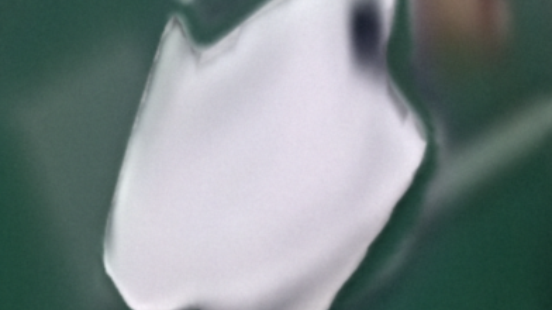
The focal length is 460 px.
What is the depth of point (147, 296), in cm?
11.4
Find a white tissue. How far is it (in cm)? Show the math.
Position in the image: (272, 135)
Edge pixels: (140, 99), (367, 247)
Size in the image = sqrt((367 - 140)**2 + (247 - 99)**2) = 271 px
Real size ~ 7.5 cm
Distance = focal length * real size / size in the image = 460 * 7.5 / 271 = 12.7 cm
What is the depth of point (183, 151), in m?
0.12
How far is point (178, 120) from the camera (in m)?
0.12
